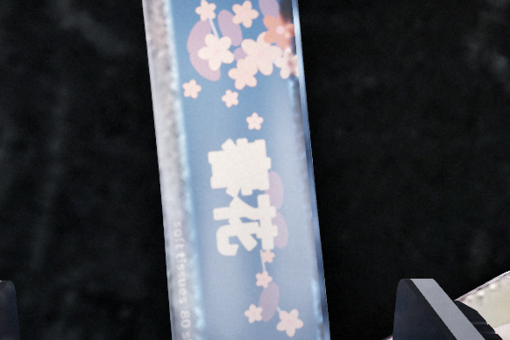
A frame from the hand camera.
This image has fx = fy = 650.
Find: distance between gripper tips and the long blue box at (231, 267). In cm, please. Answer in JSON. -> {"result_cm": 5.0}
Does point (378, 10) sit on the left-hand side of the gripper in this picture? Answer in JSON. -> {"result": false}
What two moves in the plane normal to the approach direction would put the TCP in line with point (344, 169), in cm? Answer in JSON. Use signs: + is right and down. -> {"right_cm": 5.1, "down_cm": -1.1}
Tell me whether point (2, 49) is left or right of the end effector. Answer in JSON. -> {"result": "left"}
